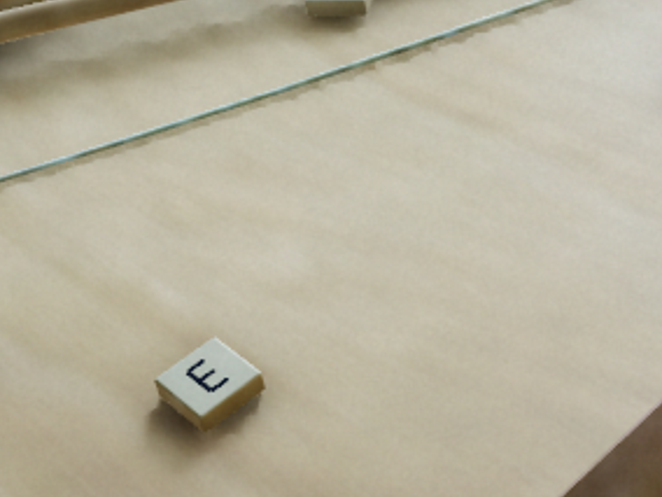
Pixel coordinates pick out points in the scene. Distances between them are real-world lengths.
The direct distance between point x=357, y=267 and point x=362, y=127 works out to 5.8 cm.
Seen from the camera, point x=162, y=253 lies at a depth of 43.9 cm.
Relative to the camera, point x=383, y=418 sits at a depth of 38.2 cm.
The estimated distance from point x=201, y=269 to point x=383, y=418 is 7.6 cm.
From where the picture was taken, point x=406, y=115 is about 46.5 cm away.
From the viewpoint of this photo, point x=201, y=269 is 43.2 cm away.
